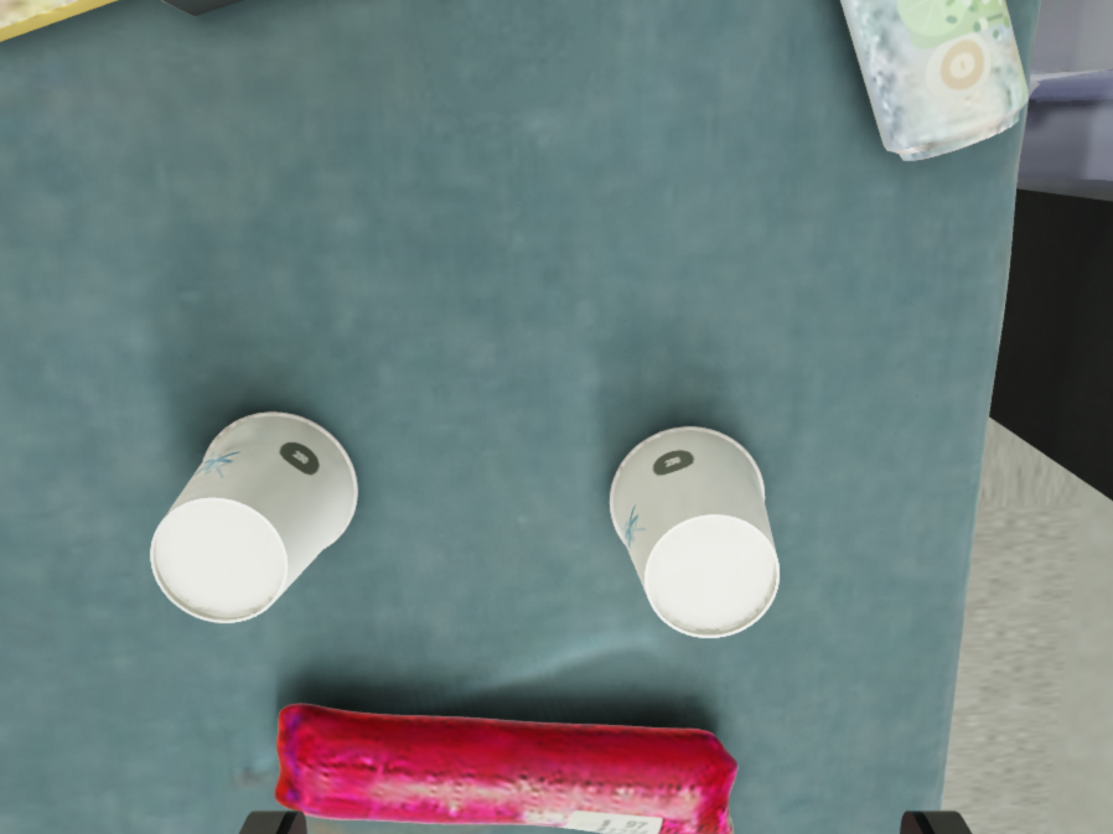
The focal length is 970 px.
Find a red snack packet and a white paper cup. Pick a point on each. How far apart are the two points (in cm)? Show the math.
Red snack packet: at (543, 781), depth: about 44.0 cm
White paper cup: at (724, 535), depth: about 37.2 cm
Offset across the image: about 14.1 cm
Depth offset = 44.0 - 37.2 = 6.8 cm
Total distance = sqrt(offset across the image^2 + depth offset^2) = sqrt(14.1^2 + 6.8^2) = 15.7 cm
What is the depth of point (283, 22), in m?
0.393
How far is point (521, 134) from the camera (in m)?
0.406
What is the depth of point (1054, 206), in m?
0.531
